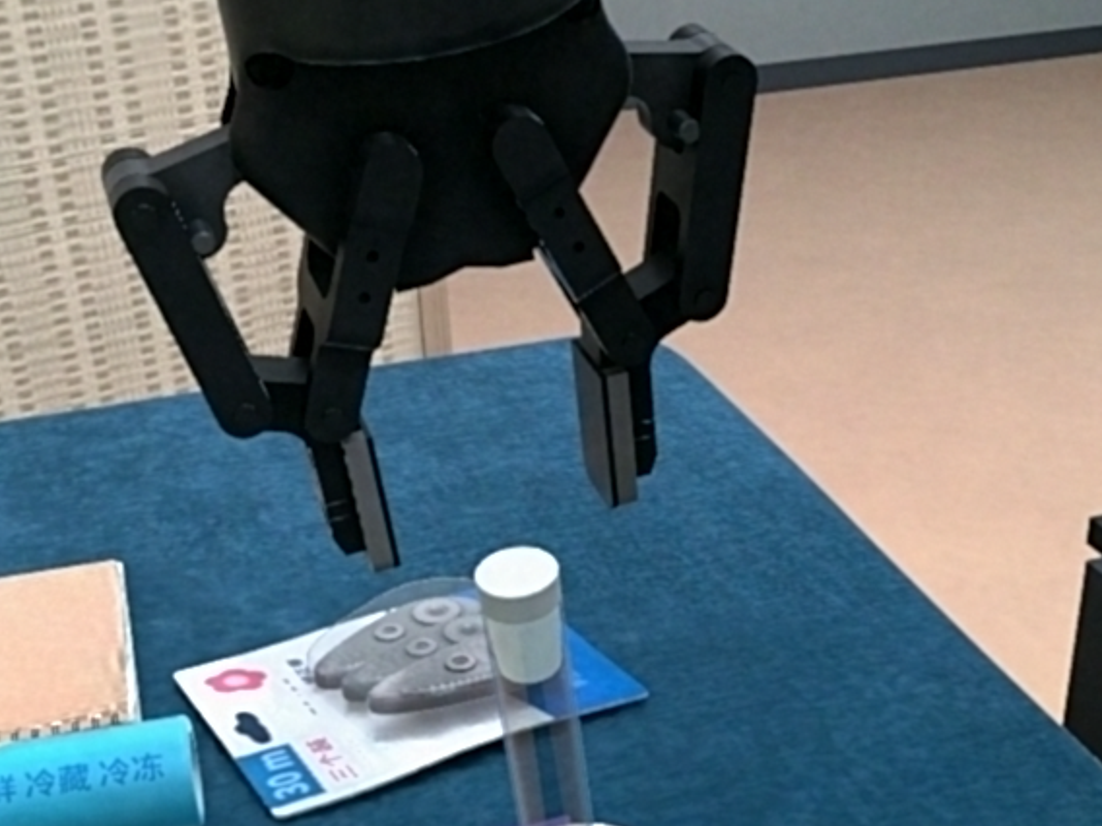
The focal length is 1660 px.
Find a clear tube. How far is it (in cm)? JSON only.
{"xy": [522, 685], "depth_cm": 41.9}
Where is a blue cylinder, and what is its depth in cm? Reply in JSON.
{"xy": [117, 784], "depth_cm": 63.5}
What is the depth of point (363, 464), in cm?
37.0
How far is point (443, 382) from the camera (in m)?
1.050
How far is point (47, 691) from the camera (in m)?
0.740
